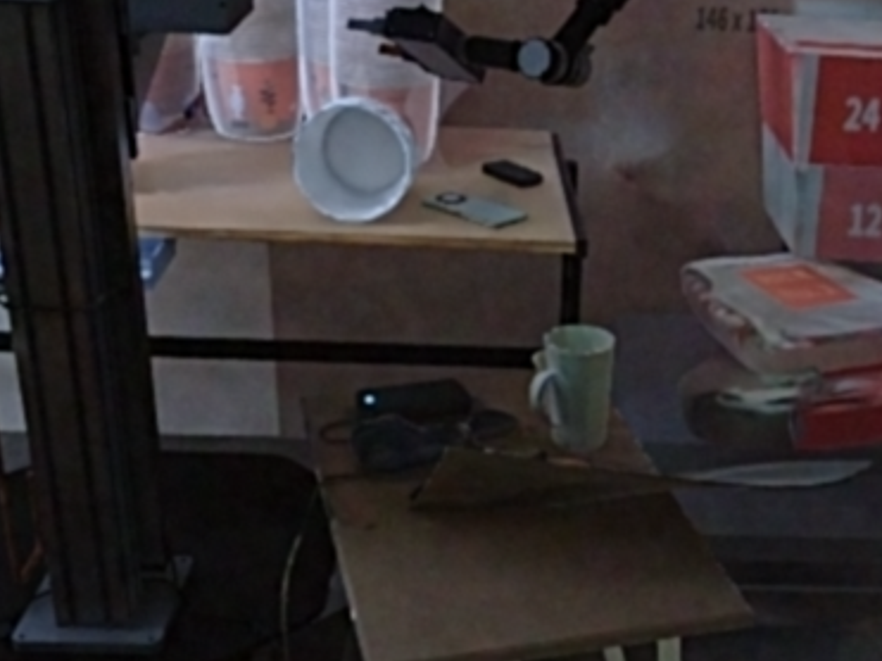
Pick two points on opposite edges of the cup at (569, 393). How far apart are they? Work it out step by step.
True size ~ 16.3 cm
Endpoints: (564, 449), (576, 326)
Size in pixels = sqrt((576 - 564)**2 + (449 - 326)**2) = 124 px
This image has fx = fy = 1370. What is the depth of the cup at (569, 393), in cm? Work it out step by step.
Distance from the camera = focal length * true size / size in pixels = 1370 * 16.3 / 124 = 180.1 cm
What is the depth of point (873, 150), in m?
2.210
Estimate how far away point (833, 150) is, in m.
2.206
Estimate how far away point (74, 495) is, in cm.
153.5
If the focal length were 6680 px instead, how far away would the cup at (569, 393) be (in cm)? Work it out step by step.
Distance from the camera = focal length * true size / size in pixels = 6680 * 16.3 / 124 = 878.1 cm
